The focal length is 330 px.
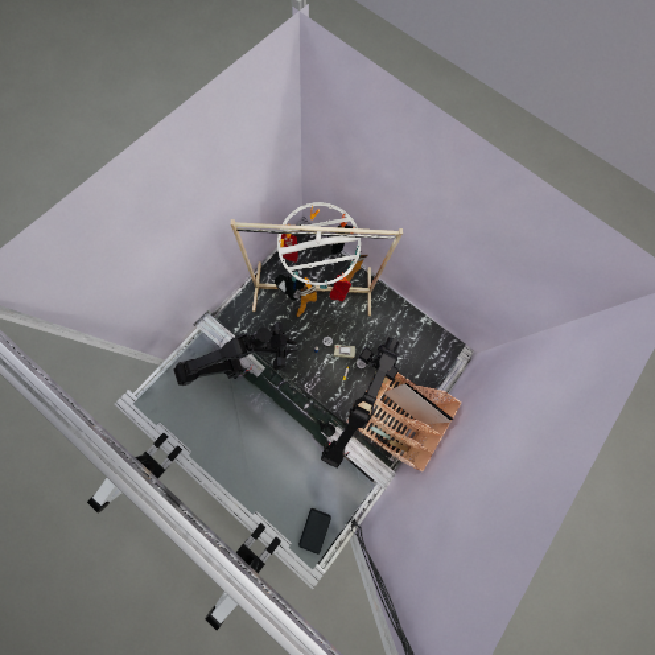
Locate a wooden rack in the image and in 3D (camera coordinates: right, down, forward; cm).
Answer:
(241, 246), at (-33.7, -31.7, 128.5)

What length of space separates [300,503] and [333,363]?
660 mm

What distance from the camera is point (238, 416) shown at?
1.570 metres

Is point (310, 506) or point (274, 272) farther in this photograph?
point (274, 272)

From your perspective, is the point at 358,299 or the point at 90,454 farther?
the point at 358,299

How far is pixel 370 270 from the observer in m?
1.772

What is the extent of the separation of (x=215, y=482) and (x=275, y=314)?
836 millimetres

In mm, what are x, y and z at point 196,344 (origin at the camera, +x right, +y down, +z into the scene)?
(-655, 82, 1642)

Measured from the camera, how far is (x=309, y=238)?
1821mm

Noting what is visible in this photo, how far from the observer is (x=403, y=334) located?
5.636 ft

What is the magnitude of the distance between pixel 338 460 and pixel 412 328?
0.765 metres

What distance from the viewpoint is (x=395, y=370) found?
4.889ft

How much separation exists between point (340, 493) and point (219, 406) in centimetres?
69.7

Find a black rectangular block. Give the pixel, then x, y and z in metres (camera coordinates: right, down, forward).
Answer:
(310, 536), at (-0.072, 0.916, 1.433)

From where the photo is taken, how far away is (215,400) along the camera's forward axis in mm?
1582

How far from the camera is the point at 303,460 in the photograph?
5.052 feet

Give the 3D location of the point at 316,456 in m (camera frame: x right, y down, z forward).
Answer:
(-0.052, 0.607, 1.547)

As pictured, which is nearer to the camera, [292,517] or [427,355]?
[292,517]

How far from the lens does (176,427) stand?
1.543 meters

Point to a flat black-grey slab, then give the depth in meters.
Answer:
(425, 408), 1.393 meters

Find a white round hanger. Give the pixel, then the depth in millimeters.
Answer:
(295,275), 1315 millimeters

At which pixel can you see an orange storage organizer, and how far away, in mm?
[432, 443], 1379 mm
